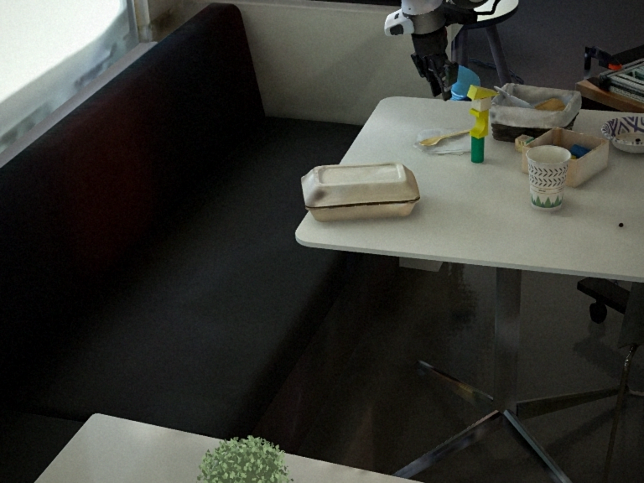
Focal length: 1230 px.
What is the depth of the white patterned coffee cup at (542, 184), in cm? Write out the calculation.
True size ≈ 13.5 cm
Edges: (537, 210), (551, 145)
Size in pixels = √((551 - 537)² + (210 - 145)²) = 66 px
Depth = focal length × true size / size in pixels = 1230 × 13.5 / 66 = 251.6 cm
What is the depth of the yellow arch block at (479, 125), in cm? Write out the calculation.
True size ≈ 6.1 cm
Edges: (479, 111), (479, 138)
Size in pixels = 138 - 111 = 27 px
Depth = focal length × true size / size in pixels = 1230 × 6.1 / 27 = 277.9 cm
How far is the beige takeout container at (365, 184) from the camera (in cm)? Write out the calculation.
True size ≈ 23.1 cm
Edges: (303, 195), (418, 187)
Size in pixels = √((418 - 303)² + (195 - 187)²) = 115 px
Depth = focal length × true size / size in pixels = 1230 × 23.1 / 115 = 247.1 cm
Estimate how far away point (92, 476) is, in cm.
180.5
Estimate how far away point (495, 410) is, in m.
2.92
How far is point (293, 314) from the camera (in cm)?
267.6
